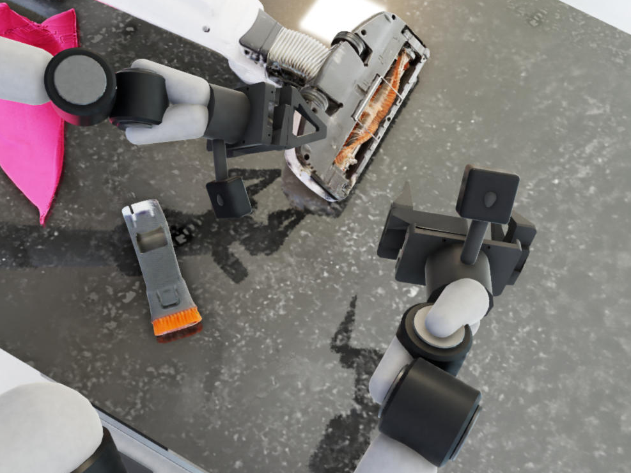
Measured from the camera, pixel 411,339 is 53 cm away.
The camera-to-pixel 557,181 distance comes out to 91 cm.
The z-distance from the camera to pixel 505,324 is 82 cm.
